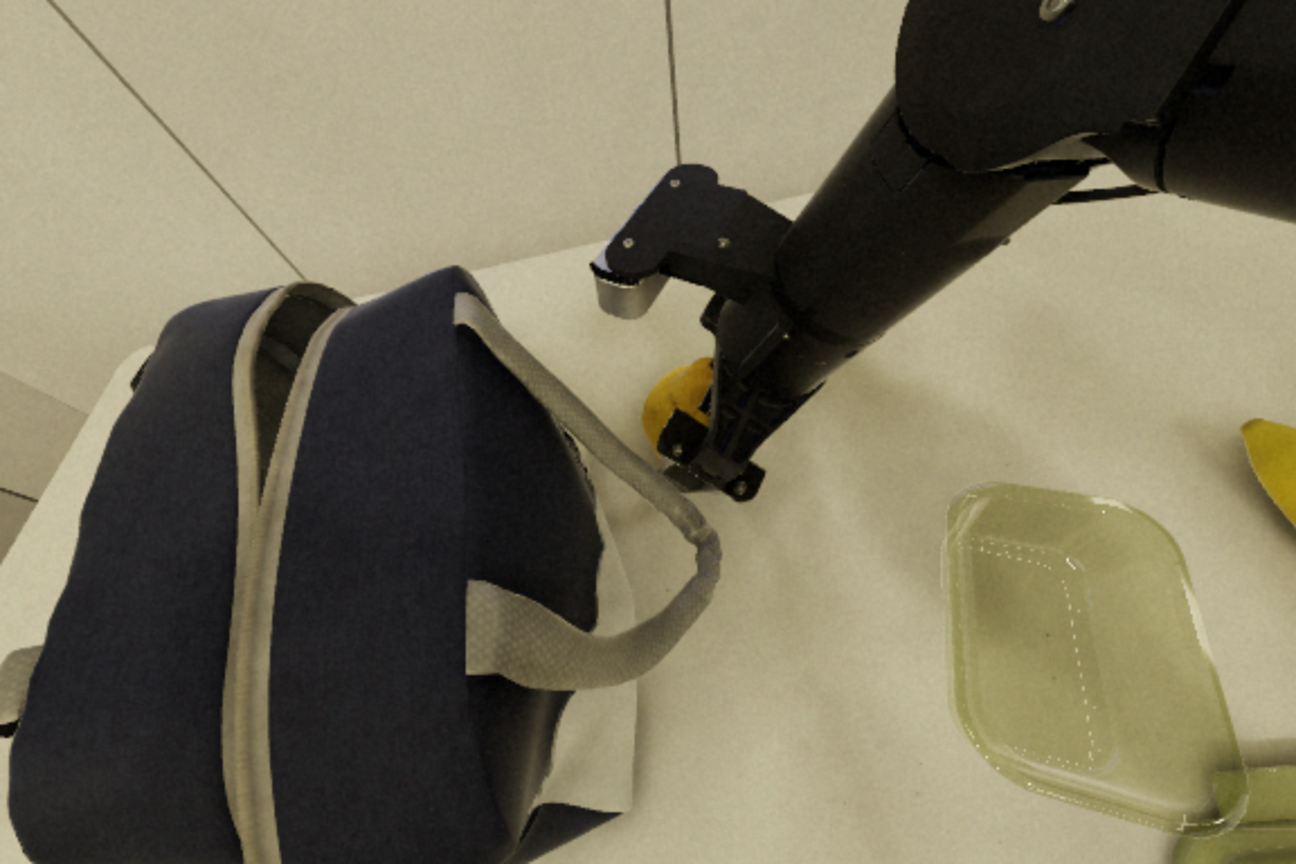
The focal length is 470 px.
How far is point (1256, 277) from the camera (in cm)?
35.0
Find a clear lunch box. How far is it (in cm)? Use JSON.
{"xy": [1099, 640], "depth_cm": 24.7}
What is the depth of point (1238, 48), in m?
0.076
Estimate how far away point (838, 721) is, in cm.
25.3
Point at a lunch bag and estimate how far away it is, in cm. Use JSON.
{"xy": [309, 482], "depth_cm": 13.3}
